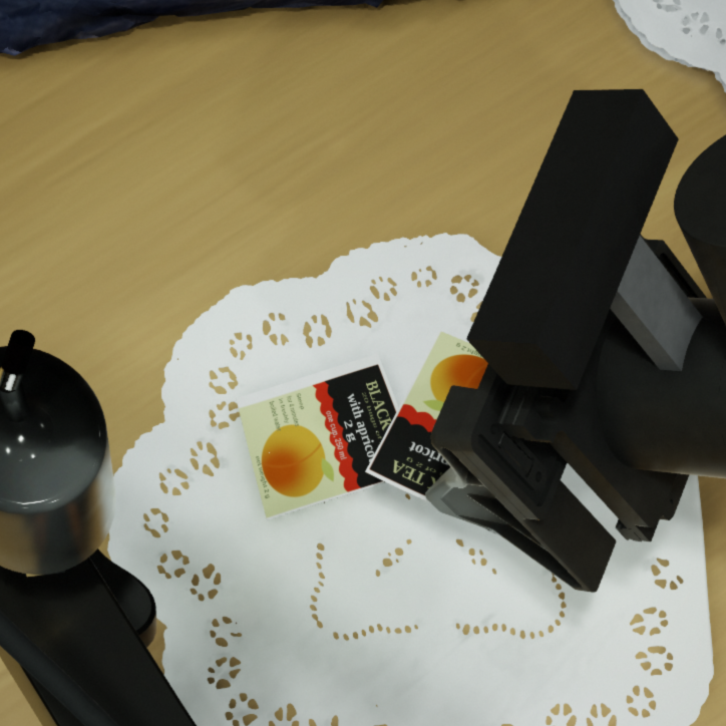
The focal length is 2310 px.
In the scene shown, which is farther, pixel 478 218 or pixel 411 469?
pixel 478 218

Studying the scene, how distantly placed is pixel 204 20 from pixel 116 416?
18.8cm

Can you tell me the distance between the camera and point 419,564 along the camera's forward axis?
895mm

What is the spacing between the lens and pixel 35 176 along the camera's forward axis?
955 mm

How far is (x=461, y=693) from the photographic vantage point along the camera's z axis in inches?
34.45

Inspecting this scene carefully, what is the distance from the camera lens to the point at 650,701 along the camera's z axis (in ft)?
2.88

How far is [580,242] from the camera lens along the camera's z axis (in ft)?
2.19

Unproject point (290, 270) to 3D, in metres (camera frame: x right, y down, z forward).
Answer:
(-0.030, -0.038, 0.946)

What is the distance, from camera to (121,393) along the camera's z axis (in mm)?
918

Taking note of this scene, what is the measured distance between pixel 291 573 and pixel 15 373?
1.778 ft

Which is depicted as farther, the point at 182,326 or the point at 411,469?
the point at 182,326

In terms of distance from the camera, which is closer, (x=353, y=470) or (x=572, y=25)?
(x=353, y=470)

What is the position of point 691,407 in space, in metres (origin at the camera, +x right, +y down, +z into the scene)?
(0.101, 0.014, 0.712)

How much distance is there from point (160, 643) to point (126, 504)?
0.06 meters

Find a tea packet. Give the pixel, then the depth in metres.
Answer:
(292, 458), 0.904 metres

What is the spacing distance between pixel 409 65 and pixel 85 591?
0.60m

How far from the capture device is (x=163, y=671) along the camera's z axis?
872 millimetres

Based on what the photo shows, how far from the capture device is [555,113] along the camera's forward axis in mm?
985
